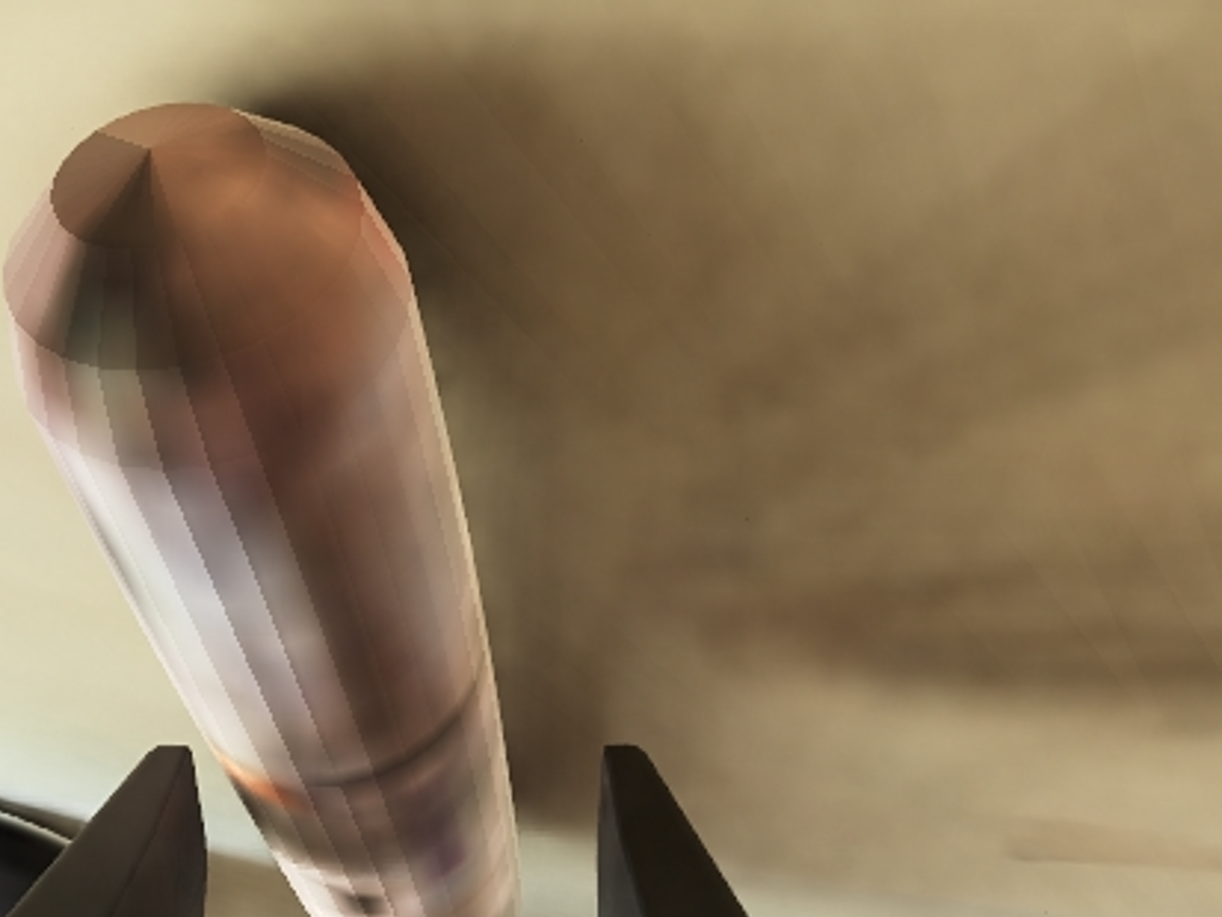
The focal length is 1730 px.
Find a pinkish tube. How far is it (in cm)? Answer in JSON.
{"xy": [326, 672], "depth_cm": 11.0}
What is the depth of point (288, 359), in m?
0.090
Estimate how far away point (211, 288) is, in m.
0.088
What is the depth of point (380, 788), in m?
0.127
